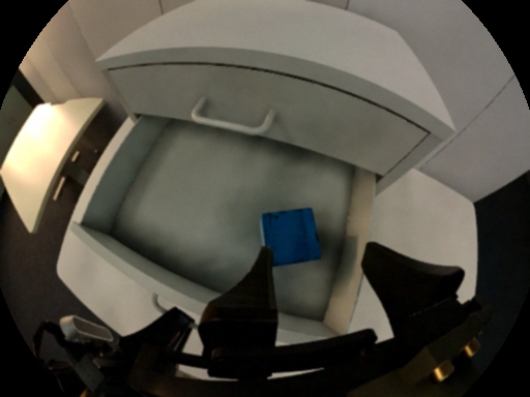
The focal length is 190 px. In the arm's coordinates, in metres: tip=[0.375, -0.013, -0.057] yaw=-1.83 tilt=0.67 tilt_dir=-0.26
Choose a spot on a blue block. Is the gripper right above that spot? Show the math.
Blue block: pixel (301, 236)
Spot straight below the gripper: (305, 259)
Gap right in the picture ≈ -0.004 m
Gap up in the picture ≈ 0.022 m
Picture right, in the arm's axes = (cos(yaw), sin(yaw)) = (cos(-1.83), sin(-1.83)) = (-0.256, -0.967)
Picture up, in the arm's axes = (-sin(yaw), cos(yaw)) = (0.967, -0.256)
Move = gap right × picture right + gap up × picture up = -0.004 × (-0.256, -0.967) + 0.022 × (0.967, -0.256) = (0.022, -0.002) m
Target = tip + move = (0.375, -0.013) + (0.022, -0.002) = (0.397, -0.015) m
Length of the move = √(0.022² + (-0.002)²) = 0.022 m
Lined up (within 0.02 m)? 0.022 ≥ 0.02, so no
